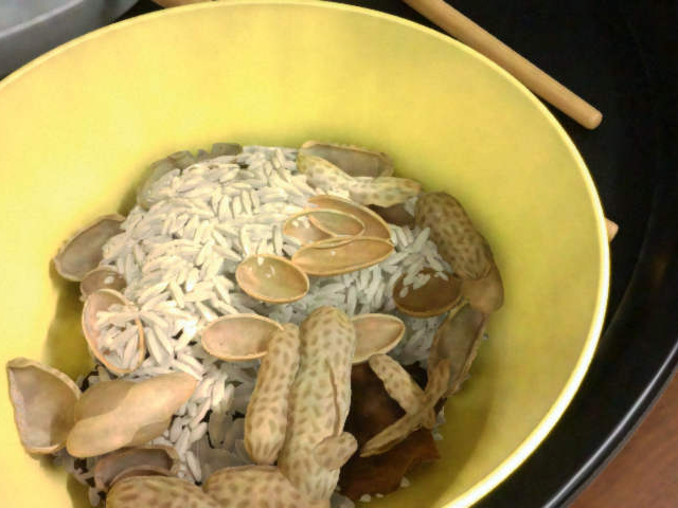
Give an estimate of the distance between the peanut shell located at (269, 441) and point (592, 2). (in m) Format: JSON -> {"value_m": 0.178}
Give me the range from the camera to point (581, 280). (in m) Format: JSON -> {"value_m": 0.131}
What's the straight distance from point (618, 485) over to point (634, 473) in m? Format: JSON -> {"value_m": 0.004}
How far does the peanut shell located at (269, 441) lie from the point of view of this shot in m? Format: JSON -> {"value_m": 0.139}
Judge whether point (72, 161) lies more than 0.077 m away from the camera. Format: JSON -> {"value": true}
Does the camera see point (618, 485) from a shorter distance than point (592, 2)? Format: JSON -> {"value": true}
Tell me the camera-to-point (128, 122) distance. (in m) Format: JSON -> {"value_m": 0.176}
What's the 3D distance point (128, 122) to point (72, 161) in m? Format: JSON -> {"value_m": 0.015}
